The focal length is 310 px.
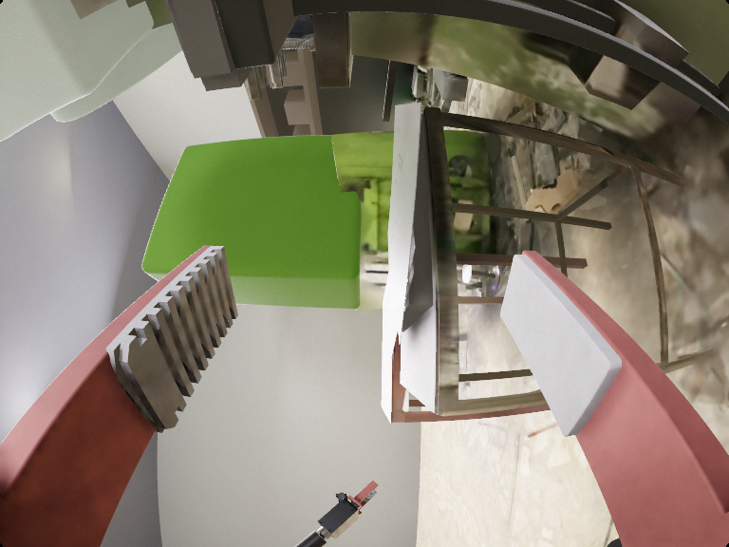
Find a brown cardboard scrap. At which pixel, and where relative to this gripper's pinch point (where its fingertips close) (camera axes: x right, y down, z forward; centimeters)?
(568, 184), offset (66.5, -29.3, 76.8)

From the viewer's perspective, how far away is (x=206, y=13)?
126 millimetres

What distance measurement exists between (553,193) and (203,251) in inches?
45.33

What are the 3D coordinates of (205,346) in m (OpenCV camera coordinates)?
(-0.035, 0.016, 0.061)

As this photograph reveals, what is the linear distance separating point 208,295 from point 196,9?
0.617 ft

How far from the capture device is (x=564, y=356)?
47 millimetres

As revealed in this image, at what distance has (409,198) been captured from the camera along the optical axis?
0.303 meters

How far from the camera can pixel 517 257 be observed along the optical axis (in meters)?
0.068

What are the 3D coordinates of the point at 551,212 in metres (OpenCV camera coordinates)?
(0.668, -0.219, 0.966)

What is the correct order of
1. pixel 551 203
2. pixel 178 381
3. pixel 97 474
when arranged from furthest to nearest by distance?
pixel 551 203
pixel 178 381
pixel 97 474

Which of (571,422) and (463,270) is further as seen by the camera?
(463,270)

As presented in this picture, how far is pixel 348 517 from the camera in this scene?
0.545 meters

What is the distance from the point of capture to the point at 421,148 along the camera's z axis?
40.1cm

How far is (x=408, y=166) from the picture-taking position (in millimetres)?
311

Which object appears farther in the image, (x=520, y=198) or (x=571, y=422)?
(x=520, y=198)

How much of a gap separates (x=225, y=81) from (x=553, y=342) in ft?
0.804

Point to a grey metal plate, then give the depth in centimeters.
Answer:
(410,113), 29.0 centimeters

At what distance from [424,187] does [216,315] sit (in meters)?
0.355

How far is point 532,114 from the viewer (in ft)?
3.365
